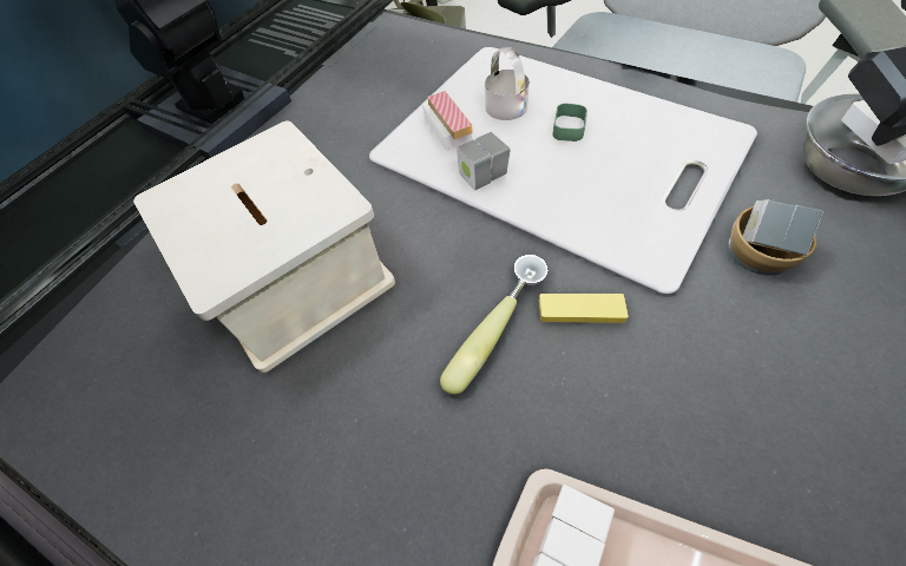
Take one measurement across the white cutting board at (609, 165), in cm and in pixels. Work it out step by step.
Real size ≈ 36.9 cm
Edges: (438, 88), (715, 214)
Apparent size = √((715 - 438)² + (214 - 88)²) = 304 px
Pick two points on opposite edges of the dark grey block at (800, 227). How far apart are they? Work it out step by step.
Real size ≈ 3.9 cm
Edges: (792, 252), (808, 207)
Apparent size = √((808 - 792)² + (252 - 207)²) = 48 px
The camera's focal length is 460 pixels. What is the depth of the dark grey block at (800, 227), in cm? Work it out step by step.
Distance from the camera = focal length · real size / apparent size = 460 · 3.9 / 48 = 37.4 cm
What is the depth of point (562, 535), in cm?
28.5
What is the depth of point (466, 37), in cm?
68.7
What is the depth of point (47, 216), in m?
0.541
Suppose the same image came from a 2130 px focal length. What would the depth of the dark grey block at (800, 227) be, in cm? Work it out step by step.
Distance from the camera = focal length · real size / apparent size = 2130 · 3.9 / 48 = 173.1 cm
